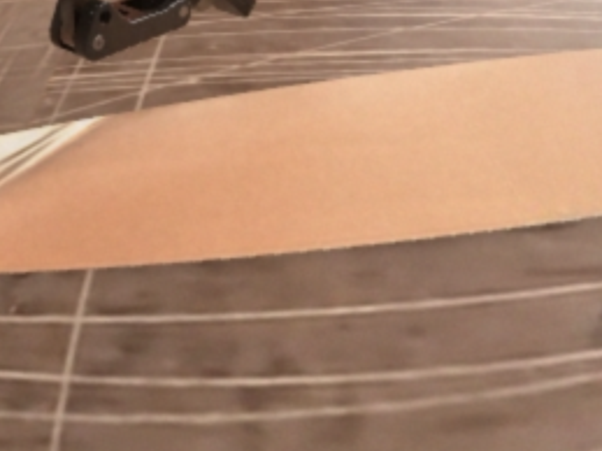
* **depth to point (x=219, y=145):** 297 millimetres
* **3D distance between point (x=82, y=138) and point (x=52, y=182):** 34 millimetres
* **deeper object, point (x=68, y=184) vs point (x=435, y=70):** point (x=435, y=70)
* **point (x=122, y=161) depth from viewpoint:** 292 millimetres
* **point (x=129, y=133) z distance from camera:** 307 millimetres
* **sensor-to-point (x=52, y=182) distance:** 284 millimetres
* **lens-to-point (x=82, y=138) distance:** 306 millimetres
